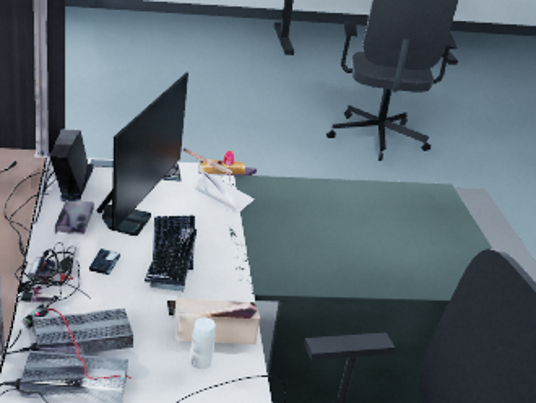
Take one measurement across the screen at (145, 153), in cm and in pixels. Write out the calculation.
Real size ~ 48.4 cm
Endpoints: (126, 233), (159, 96)
Size in pixels = sqrt((159 - 126)**2 + (233 - 96)**2) = 141 px
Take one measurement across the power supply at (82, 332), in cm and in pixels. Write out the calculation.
Real size ~ 26.7 cm
Endpoints: (34, 338), (131, 327)
Size in pixels = sqrt((131 - 34)**2 + (338 - 327)**2) = 98 px
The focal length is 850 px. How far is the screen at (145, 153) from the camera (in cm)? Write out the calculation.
Depth = focal length * real size / size in pixels = 850 * 48.4 / 141 = 291.8 cm
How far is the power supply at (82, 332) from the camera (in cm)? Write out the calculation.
Depth = focal length * real size / size in pixels = 850 * 26.7 / 98 = 231.6 cm
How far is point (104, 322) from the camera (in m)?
2.379
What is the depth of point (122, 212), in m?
2.642
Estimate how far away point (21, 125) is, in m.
3.278
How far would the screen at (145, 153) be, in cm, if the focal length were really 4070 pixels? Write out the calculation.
Depth = focal length * real size / size in pixels = 4070 * 48.4 / 141 = 1397.1 cm
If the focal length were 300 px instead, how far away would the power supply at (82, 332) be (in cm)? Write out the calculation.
Depth = focal length * real size / size in pixels = 300 * 26.7 / 98 = 81.7 cm
